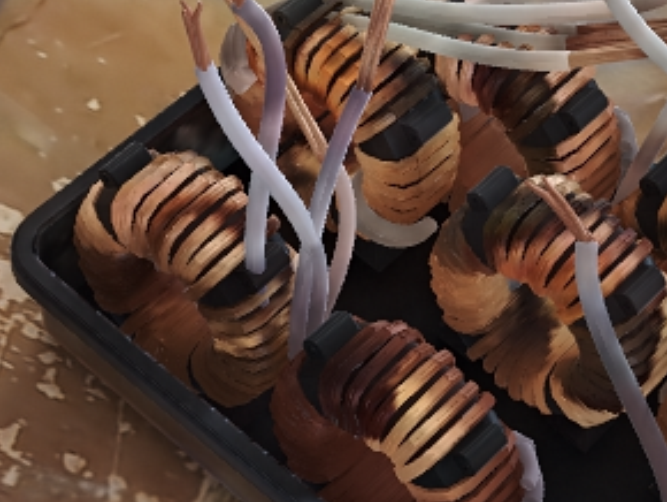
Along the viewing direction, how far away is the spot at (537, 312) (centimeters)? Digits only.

101.0

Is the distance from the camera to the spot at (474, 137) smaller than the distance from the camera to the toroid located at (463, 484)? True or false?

False

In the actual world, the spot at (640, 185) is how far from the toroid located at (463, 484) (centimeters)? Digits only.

16.7

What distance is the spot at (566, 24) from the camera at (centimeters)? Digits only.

100.3

